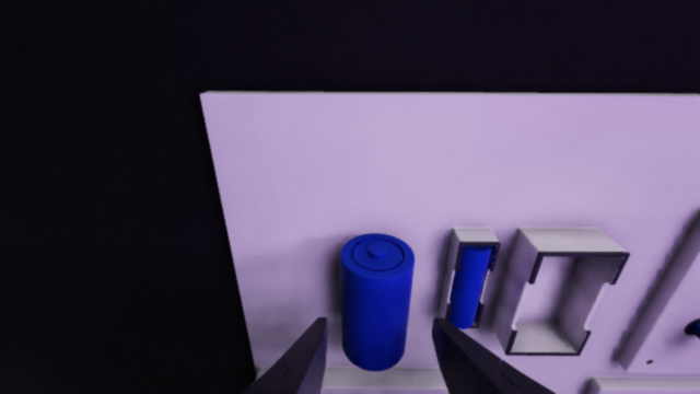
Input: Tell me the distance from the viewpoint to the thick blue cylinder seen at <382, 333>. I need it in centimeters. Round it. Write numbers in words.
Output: Fourteen centimetres.
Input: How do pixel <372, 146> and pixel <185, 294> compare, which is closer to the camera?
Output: Pixel <372, 146>.
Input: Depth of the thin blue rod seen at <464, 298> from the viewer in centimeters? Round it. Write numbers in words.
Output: Fifteen centimetres.
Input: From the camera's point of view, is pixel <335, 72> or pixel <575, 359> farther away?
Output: Pixel <575, 359>.
